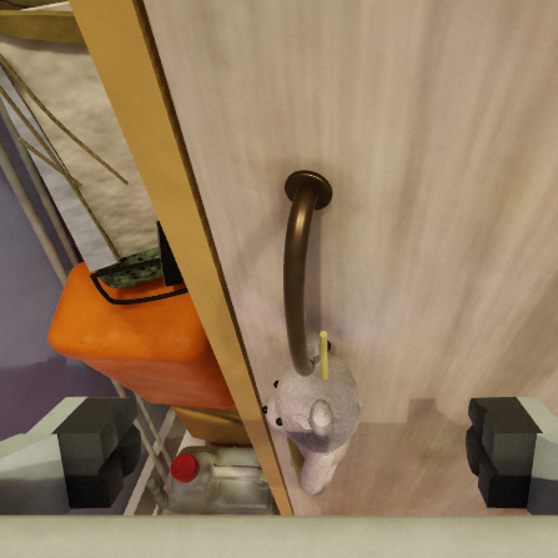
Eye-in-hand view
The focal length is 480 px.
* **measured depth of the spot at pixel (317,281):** 221 mm
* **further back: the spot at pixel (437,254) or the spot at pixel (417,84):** the spot at pixel (437,254)
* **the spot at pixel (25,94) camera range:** 394 mm
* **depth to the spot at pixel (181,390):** 749 mm
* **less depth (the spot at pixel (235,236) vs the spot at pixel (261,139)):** the spot at pixel (261,139)
